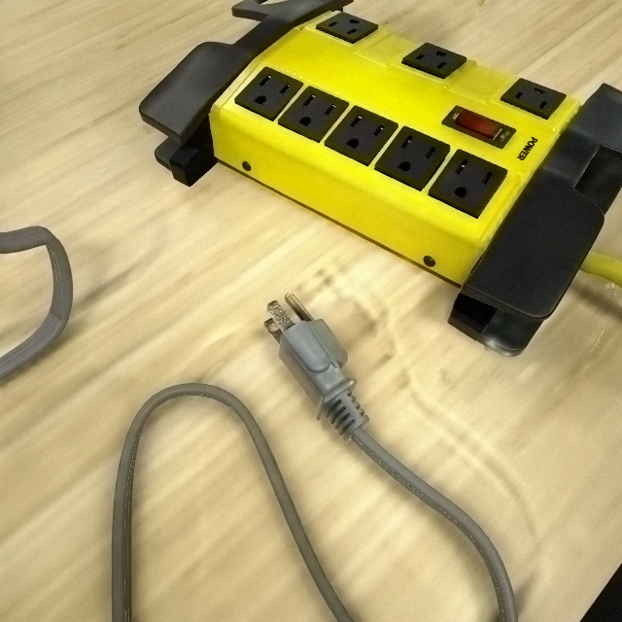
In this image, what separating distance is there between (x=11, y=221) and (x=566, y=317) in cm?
29.0

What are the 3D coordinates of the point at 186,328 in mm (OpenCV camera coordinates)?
(-59, 8, 263)

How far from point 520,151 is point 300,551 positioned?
0.20 metres

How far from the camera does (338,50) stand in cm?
30.7

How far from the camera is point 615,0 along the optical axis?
0.40m

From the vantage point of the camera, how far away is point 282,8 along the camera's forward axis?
0.33 meters

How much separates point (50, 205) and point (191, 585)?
0.703 ft

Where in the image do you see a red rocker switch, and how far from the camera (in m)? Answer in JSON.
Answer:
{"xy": [467, 120], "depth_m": 0.270}

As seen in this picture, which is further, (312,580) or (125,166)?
(125,166)

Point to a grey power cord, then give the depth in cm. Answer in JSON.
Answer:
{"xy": [125, 493], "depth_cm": 21.5}

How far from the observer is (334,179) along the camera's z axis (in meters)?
0.27

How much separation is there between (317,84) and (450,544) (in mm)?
225

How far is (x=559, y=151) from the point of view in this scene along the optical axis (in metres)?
0.26

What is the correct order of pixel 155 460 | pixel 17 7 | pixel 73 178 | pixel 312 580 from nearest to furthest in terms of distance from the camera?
pixel 312 580, pixel 155 460, pixel 73 178, pixel 17 7

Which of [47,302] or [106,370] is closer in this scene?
[106,370]

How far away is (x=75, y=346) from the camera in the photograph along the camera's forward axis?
0.26 meters

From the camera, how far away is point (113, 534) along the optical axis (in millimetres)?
206

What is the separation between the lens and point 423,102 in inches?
11.08

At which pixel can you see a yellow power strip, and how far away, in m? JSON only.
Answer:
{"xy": [369, 99], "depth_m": 0.282}

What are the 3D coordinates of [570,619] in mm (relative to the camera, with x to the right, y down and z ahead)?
(91, 109, 196)
